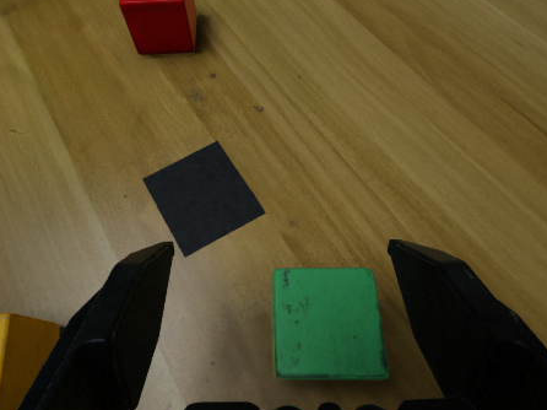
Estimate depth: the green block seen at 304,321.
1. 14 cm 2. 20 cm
1. 14 cm
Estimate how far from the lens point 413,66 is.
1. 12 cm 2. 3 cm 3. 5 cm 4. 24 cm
4. 24 cm
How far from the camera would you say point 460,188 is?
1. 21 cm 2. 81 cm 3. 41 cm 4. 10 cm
1. 21 cm
